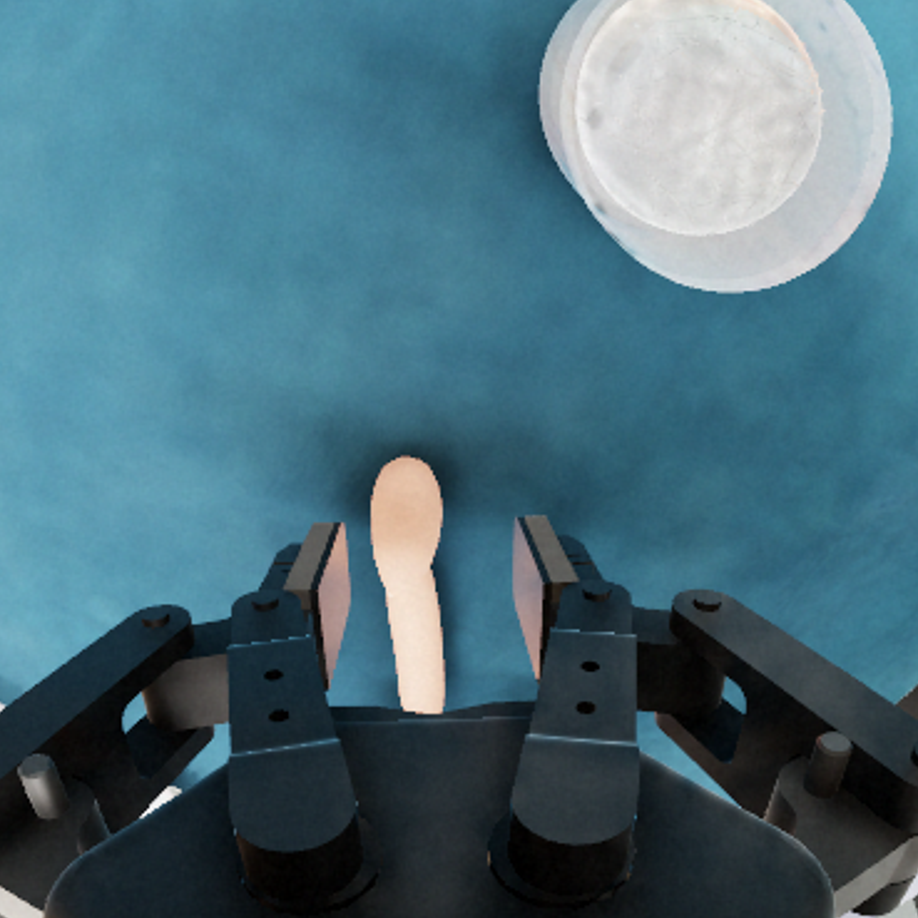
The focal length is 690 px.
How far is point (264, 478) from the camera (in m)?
0.179
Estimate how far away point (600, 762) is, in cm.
6.4
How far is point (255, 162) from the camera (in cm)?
12.8
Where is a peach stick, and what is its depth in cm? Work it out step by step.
Location: (396, 543)
Endpoints: (373, 544), (437, 544)
Size in the image = 437 − 373 = 64 px
Real size ≈ 1.6 cm
Depth = focal length × real size ÷ size in the image = 690 × 1.6 ÷ 64 = 17.2 cm
